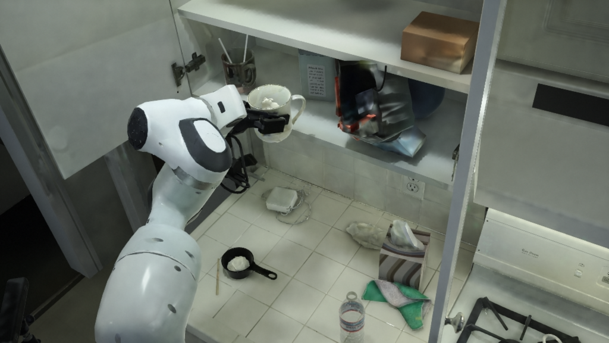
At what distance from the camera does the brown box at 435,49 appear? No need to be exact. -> Approx. 0.9 m.
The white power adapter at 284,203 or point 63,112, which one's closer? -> Point 63,112.
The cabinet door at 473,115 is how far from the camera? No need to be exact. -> Approx. 0.5 m.
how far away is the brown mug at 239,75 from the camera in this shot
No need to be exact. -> Approx. 1.3 m.
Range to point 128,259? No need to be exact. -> Approx. 0.7 m.
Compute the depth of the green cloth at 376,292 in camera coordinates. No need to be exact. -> Approx. 1.4 m.
